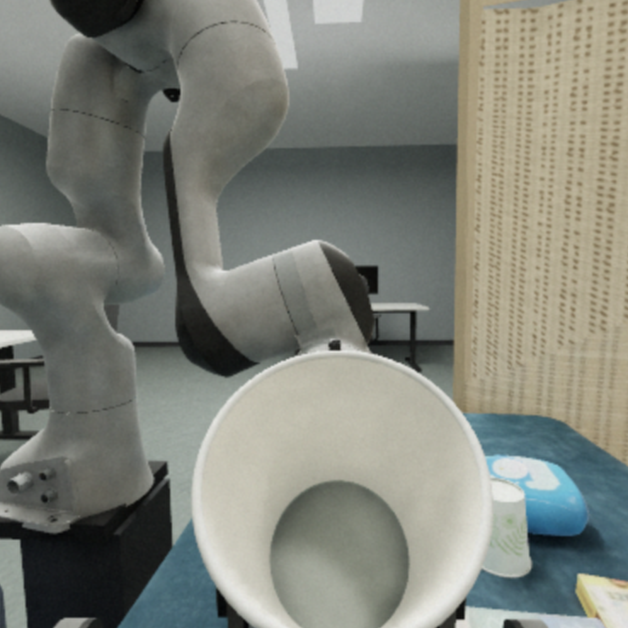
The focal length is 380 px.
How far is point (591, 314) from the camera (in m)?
0.883
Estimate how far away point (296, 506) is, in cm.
15.9
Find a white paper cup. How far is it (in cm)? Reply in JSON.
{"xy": [387, 540], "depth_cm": 14.9}
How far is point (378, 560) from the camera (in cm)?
14.4
